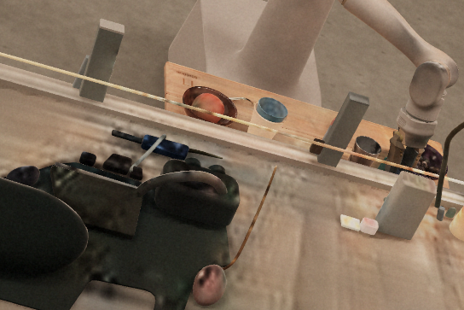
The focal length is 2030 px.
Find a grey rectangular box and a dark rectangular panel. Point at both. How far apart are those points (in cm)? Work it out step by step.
Grey rectangular box: at (403, 202), depth ≈ 447.8 cm
Dark rectangular panel: at (107, 203), depth ≈ 416.7 cm
Offset in the image plane ≈ 60.6 cm
Depth offset = 447.8 - 416.7 = 31.1 cm
Straight-line distance = sqrt(offset in the image plane^2 + depth offset^2) = sqrt(60.6^2 + 31.1^2) = 68.1 cm
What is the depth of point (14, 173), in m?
4.100
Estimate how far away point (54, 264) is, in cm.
392.3
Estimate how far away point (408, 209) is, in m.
4.491
